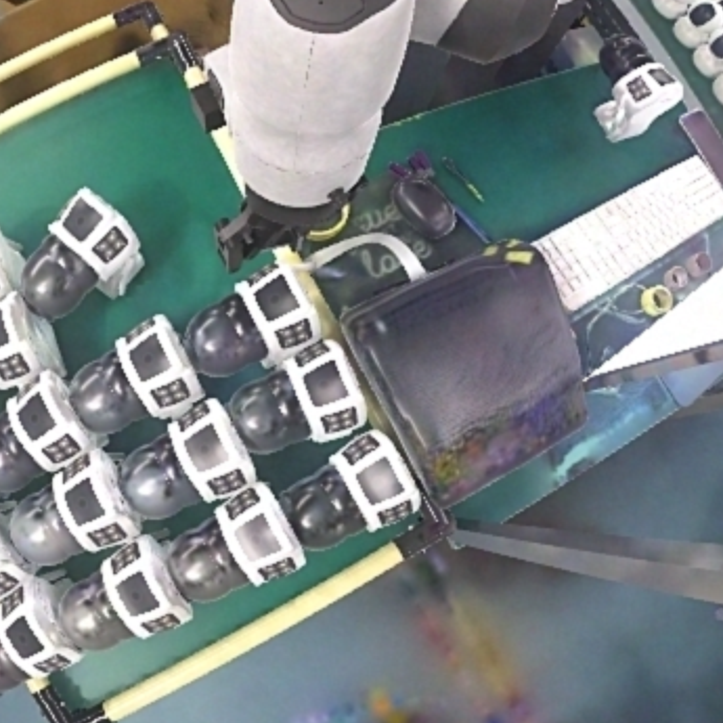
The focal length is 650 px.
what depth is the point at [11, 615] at 597 mm
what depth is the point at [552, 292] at 751 mm
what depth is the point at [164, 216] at 856 mm
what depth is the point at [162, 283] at 839 mm
